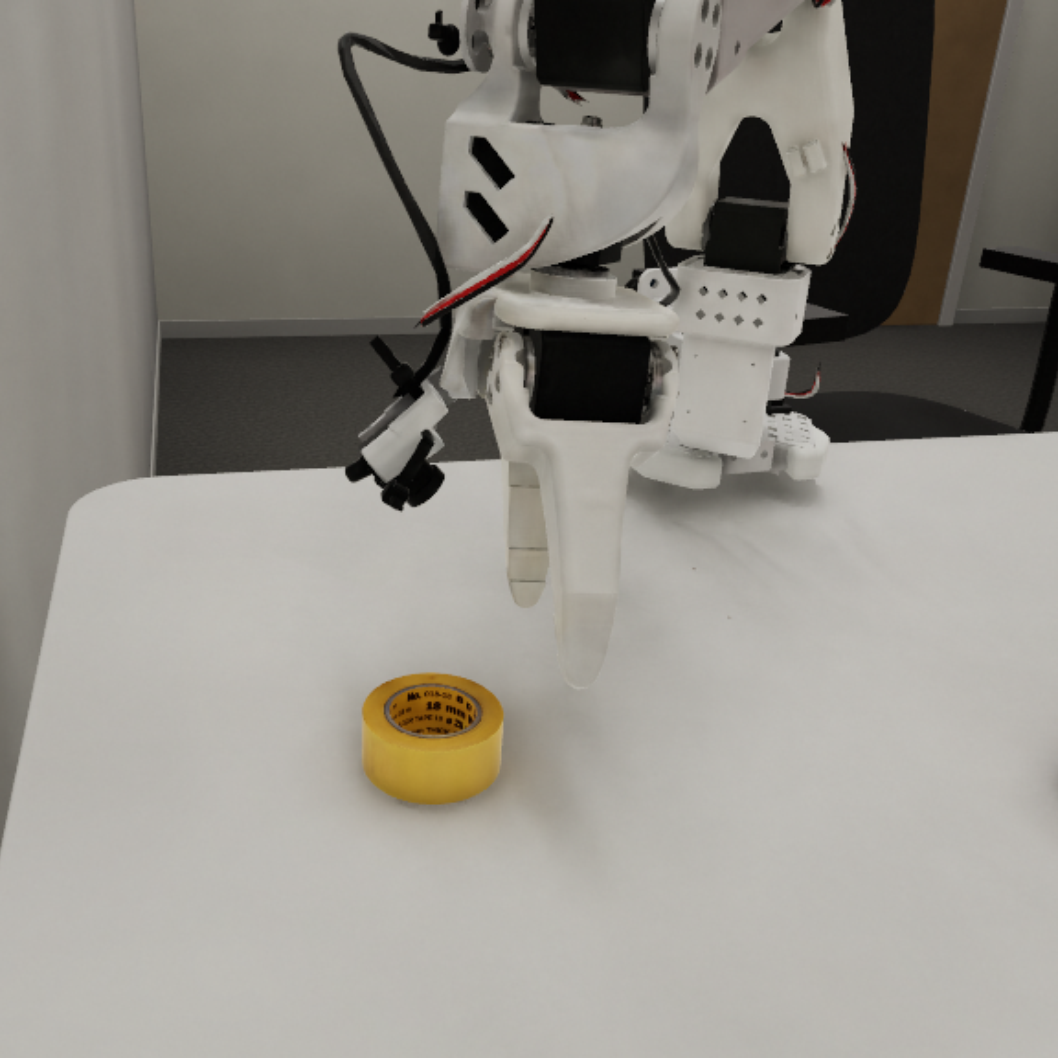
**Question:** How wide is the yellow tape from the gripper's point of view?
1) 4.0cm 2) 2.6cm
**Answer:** 1) 4.0cm

